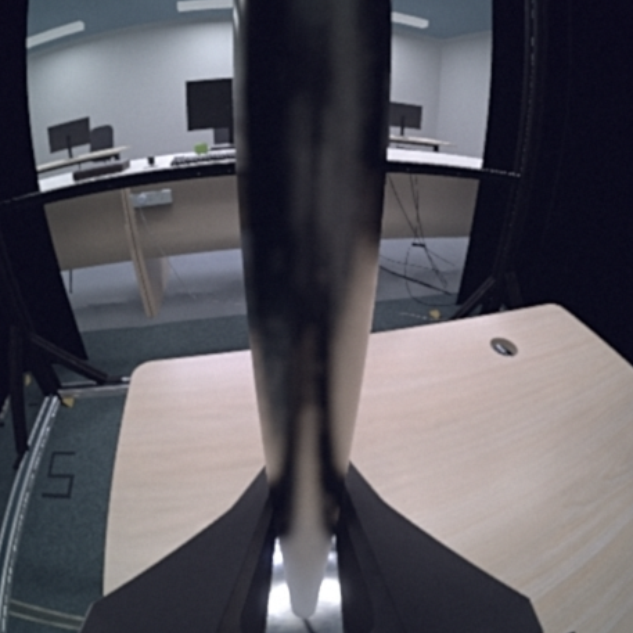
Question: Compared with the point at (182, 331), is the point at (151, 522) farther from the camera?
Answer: nope

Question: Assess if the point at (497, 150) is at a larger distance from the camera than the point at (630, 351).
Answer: yep

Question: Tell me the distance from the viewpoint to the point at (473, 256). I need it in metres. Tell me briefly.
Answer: Looks like 1.51 meters.

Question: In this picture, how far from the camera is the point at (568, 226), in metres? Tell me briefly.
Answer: 1.20 meters.

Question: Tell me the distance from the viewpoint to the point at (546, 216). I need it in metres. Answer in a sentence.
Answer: The point at (546, 216) sits about 1.34 meters away.

